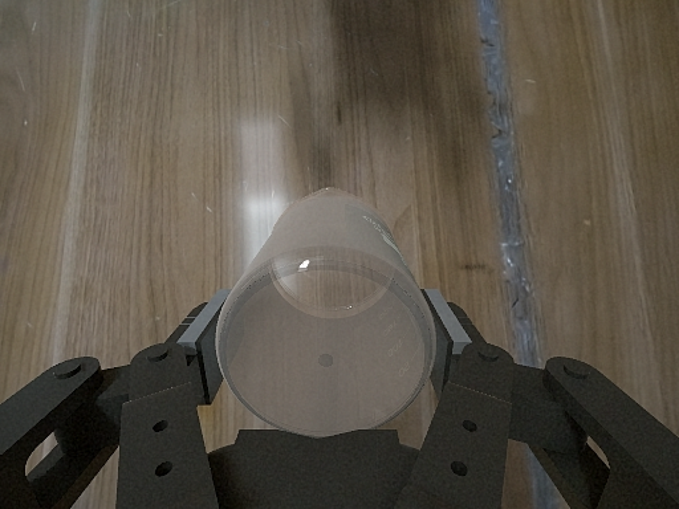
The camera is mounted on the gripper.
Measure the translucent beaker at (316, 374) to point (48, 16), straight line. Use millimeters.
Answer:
405 mm.
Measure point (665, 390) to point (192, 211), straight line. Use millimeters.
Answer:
387 mm.
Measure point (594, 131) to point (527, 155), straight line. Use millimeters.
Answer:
61 mm.
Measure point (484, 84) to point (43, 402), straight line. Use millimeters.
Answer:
333 mm.
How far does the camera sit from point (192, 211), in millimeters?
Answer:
267 mm.
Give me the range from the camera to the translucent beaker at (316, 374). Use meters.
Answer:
0.10 m.
